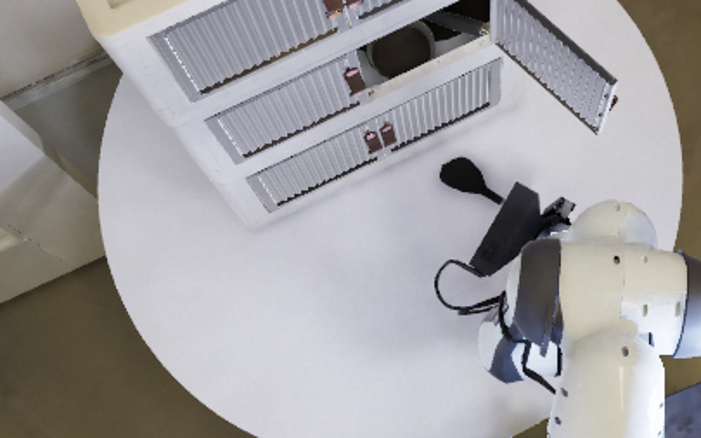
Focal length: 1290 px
Query: Pick the nearer of the turner at (450, 175) and the cabinet tier at (291, 104).
Result: the cabinet tier
Query: So how far is the turner at (450, 175) from the cabinet tier at (291, 104)? I need it in m. No need to be exact.
Result: 0.4 m
Query: Work out how far the spot at pixel (156, 7) is from the camera's viewpoint. I need it in m. No need to be exact.
Result: 1.2 m
Query: Distance of the spot at pixel (281, 222) relative to the spot at pixel (353, 229)? I need it in m. No need to be exact.
Result: 0.1 m
